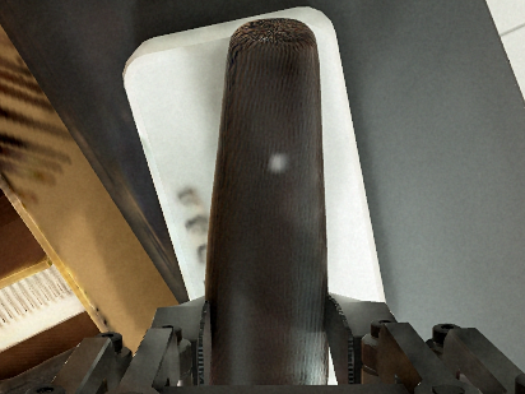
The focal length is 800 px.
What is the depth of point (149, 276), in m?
0.29
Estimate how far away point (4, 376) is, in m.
0.33
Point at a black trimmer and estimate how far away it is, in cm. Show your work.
Position in the image: (260, 265)
Opposite edges: (211, 201), (324, 201)
Size in the image = 324 - 211 = 113 px
Real size: about 3.0 cm
Distance from the camera = focal length * real size / size in the image = 800 * 3.0 / 113 = 21.2 cm
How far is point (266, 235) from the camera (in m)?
0.21
